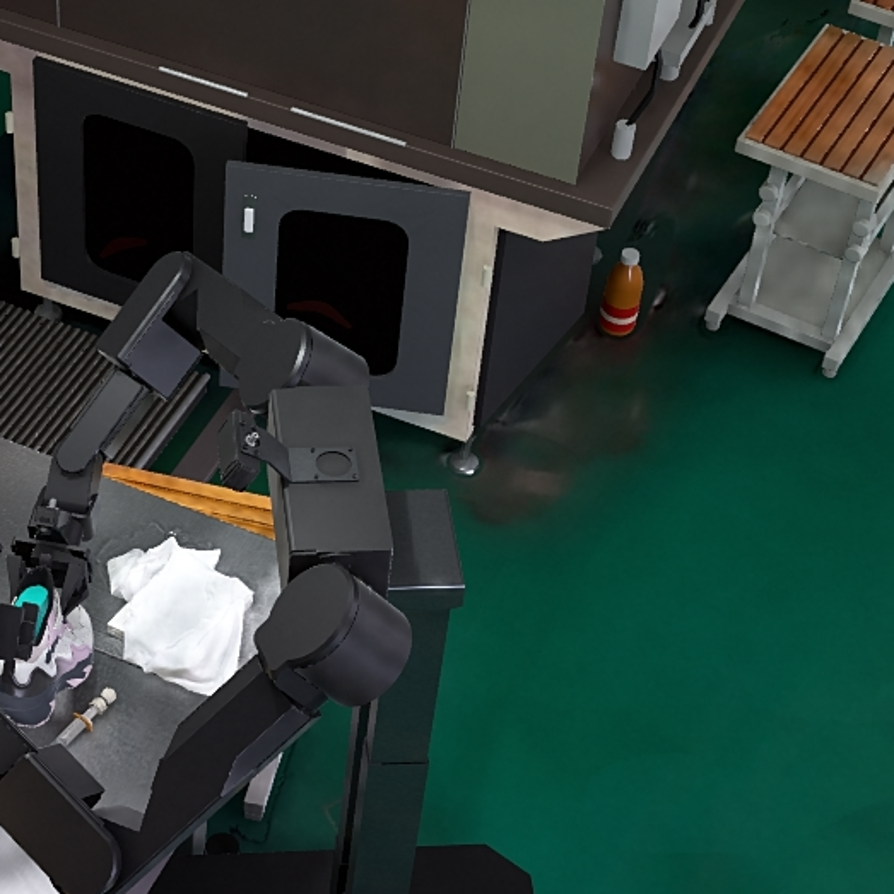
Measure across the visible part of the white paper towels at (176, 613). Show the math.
Physical size ~ 15.6 cm
Endpoints: (131, 602), (242, 630)
Apparent size = sqrt((242 - 131)**2 + (630 - 602)**2) = 114 px
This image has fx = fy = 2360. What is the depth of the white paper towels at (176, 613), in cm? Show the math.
Distance from the camera = focal length * physical size / apparent size = 2360 * 15.6 / 114 = 322.9 cm
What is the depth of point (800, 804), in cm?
407.0
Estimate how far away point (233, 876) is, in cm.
359.1
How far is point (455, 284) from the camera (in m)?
4.241
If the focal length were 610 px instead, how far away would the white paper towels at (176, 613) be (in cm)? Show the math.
Distance from the camera = focal length * physical size / apparent size = 610 * 15.6 / 114 = 83.5 cm
